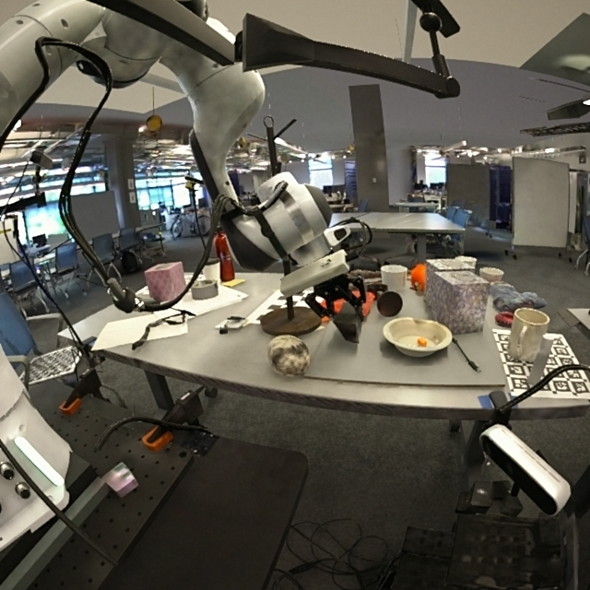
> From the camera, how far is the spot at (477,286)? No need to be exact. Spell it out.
sixty-one centimetres
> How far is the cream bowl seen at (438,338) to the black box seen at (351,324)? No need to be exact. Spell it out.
twenty-one centimetres
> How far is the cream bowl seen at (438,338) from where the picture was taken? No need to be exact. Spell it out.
sixty-three centimetres
